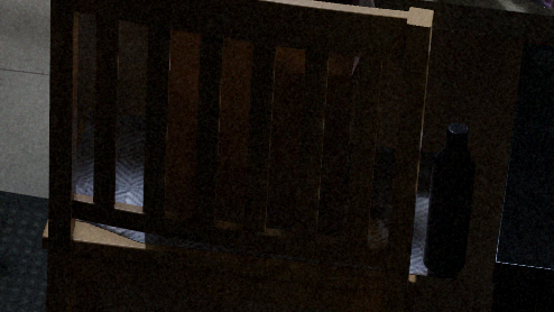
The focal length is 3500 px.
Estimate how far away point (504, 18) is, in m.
4.404
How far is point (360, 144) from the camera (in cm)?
411.6
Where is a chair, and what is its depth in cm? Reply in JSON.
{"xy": [223, 19], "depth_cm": 402.4}
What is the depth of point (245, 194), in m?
4.187
